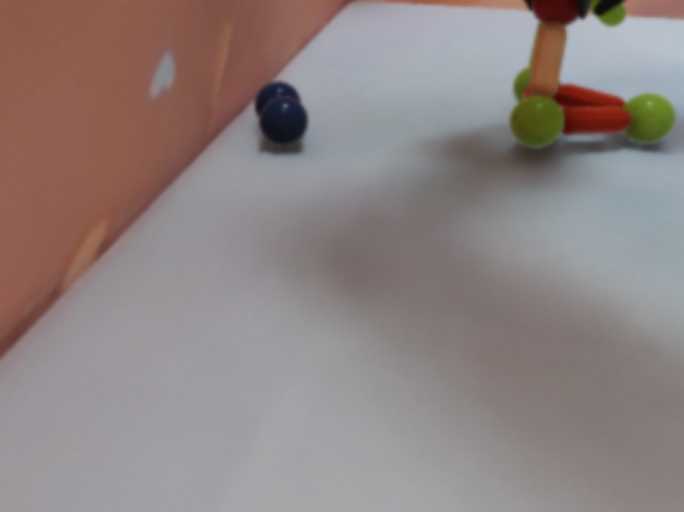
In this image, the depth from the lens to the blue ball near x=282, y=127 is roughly 49.5cm.
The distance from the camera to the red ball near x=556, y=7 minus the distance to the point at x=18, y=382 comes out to 22.0cm.
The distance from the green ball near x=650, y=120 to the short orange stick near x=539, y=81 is 8.1cm.
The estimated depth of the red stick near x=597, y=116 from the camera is 52.6cm.
